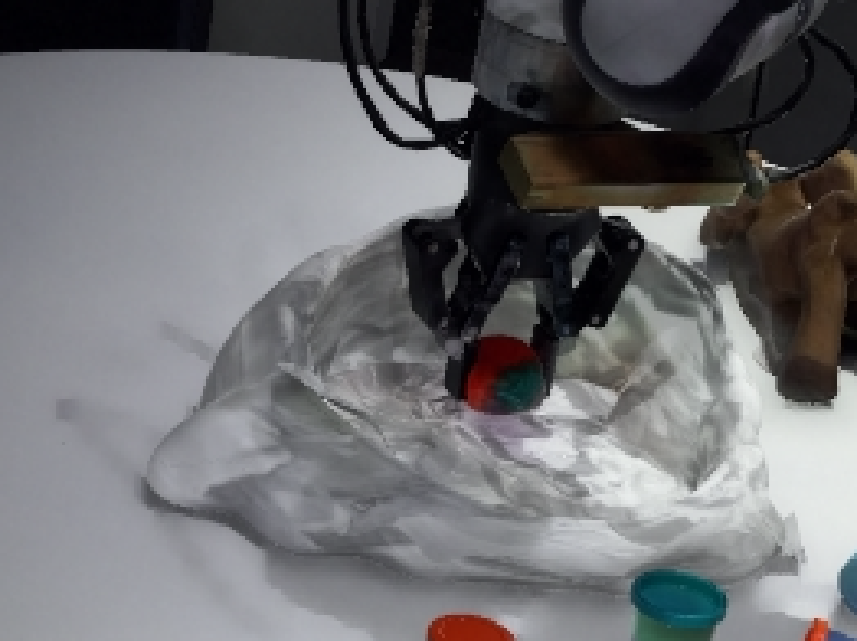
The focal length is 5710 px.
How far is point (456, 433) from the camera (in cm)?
316.7
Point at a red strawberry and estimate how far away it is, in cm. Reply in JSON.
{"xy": [495, 387], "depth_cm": 314.4}
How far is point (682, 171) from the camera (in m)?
3.045
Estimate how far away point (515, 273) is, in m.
3.129
